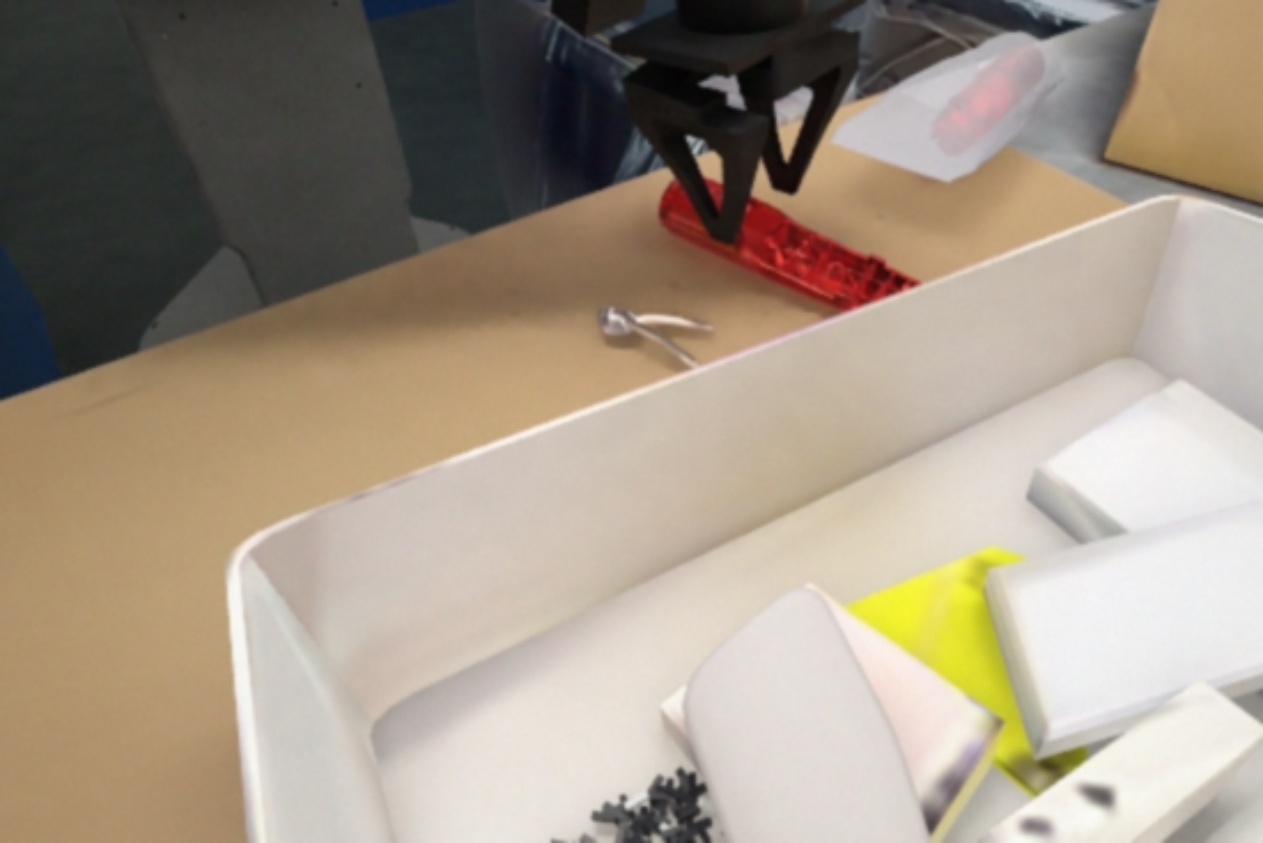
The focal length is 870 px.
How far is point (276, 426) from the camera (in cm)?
37.2
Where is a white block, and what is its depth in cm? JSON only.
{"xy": [1199, 724], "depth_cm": 22.7}
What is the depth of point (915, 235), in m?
0.48
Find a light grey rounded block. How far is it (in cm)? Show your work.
Location: (809, 715)
Opposite edges: (702, 772), (883, 708)
Span in pixels = sqrt((883 - 702)^2 + (772 - 708)^2) = 192 px
Real span: about 5.1 cm
Depth = focal length * real span / span in pixels = 870 * 5.1 / 192 = 23.1 cm
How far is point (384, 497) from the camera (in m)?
0.24
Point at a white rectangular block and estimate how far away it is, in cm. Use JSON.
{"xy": [1225, 591], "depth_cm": 26.7}
